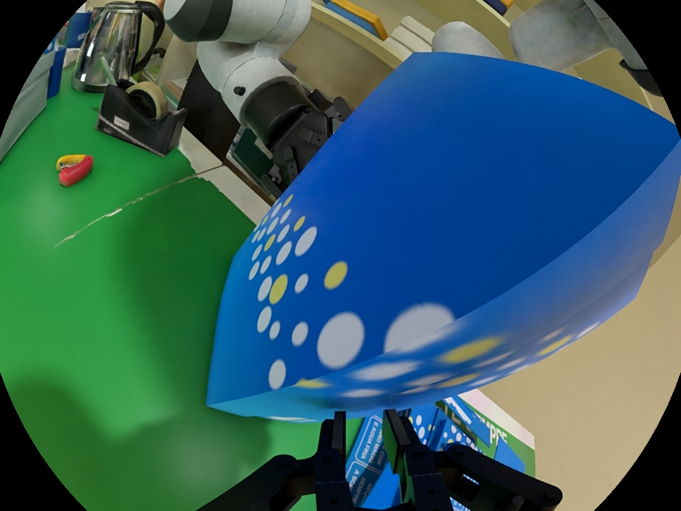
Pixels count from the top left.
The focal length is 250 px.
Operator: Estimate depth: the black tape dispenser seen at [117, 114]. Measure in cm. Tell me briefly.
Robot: It's roughly 23.2 cm from the lens.
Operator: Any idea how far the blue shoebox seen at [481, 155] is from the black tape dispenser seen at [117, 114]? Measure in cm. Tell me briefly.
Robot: Around 47.1 cm, point to point.
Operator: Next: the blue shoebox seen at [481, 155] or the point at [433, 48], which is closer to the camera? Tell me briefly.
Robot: The blue shoebox seen at [481, 155].
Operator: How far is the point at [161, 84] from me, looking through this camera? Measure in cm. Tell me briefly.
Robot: The point at [161, 84] sits about 107.7 cm away.
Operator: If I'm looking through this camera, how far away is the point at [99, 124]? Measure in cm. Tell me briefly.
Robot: 22.8 cm from the camera.
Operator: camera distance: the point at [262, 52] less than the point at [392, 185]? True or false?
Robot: False
